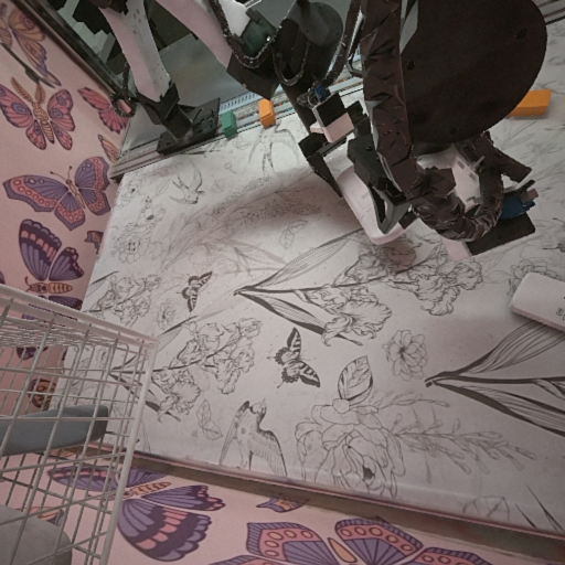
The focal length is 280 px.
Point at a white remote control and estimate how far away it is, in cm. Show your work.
Location: (532, 302)
Endpoints: (536, 319), (552, 278)
Span in the image = √((552 - 536)² + (319 - 278)²) = 44 px
Physical span ≈ 5.4 cm
Distance from the camera = focal length · physical span / span in the image = 280 · 5.4 / 44 = 34.4 cm
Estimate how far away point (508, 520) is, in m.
0.285
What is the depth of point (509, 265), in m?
0.360
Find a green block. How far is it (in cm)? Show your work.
Location: (228, 119)
Endpoints: (229, 110), (229, 136)
Span in the image = 136 - 110 = 26 px
Physical span ≈ 6.7 cm
Distance from the camera = focal length · physical span / span in the image = 280 · 6.7 / 26 = 72.2 cm
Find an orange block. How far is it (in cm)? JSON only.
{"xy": [265, 108], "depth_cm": 63.7}
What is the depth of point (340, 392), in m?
0.389
